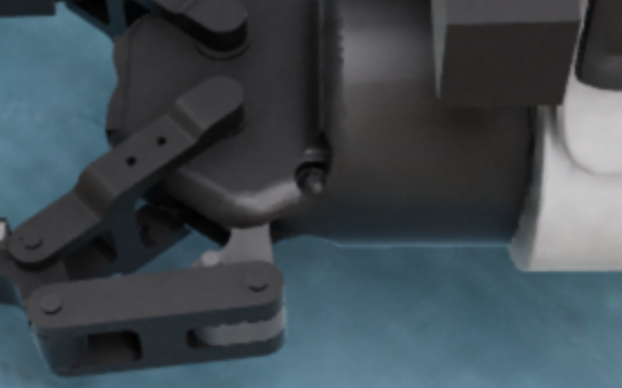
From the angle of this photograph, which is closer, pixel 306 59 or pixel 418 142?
pixel 418 142

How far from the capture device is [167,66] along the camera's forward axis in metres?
0.353

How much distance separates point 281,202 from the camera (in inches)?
13.03

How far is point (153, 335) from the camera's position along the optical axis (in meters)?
0.315

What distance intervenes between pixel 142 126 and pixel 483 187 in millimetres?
84

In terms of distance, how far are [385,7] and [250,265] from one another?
0.068 m

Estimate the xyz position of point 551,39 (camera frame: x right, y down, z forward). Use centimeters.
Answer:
(4.6, -2.9, 27.4)

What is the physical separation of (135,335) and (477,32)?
0.113 meters

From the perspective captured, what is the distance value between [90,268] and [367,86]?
3.22 inches

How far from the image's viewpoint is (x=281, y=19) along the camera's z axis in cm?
36.2

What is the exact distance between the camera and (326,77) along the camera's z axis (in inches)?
12.79

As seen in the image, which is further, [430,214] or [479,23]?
[430,214]

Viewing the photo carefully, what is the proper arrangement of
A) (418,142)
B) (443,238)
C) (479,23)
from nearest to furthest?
1. (479,23)
2. (418,142)
3. (443,238)

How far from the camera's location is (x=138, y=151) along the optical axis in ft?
1.082

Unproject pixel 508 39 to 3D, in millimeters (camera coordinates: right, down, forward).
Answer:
(38, -30, 274)

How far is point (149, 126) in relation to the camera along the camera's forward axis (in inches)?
13.16

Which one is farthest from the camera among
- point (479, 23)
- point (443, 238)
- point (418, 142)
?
point (443, 238)

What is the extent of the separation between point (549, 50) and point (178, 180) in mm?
100

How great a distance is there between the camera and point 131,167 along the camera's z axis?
0.327 meters

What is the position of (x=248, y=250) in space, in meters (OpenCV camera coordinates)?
(-0.015, 0.013, 0.328)

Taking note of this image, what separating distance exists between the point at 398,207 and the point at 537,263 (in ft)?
0.126

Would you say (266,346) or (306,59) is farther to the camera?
(306,59)

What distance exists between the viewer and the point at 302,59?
1.159 feet
